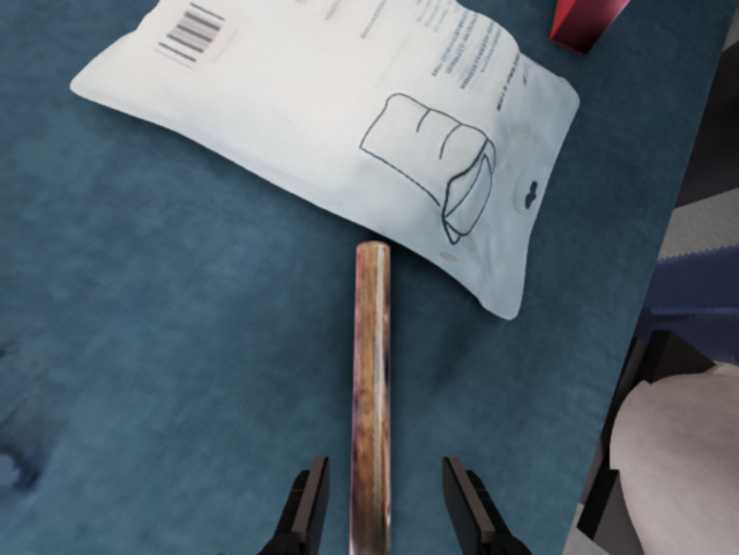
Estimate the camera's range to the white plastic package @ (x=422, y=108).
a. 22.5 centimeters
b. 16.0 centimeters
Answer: b
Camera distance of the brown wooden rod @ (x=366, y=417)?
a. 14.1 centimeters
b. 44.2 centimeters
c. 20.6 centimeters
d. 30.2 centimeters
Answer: a
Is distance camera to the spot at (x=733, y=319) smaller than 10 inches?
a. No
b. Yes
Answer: a
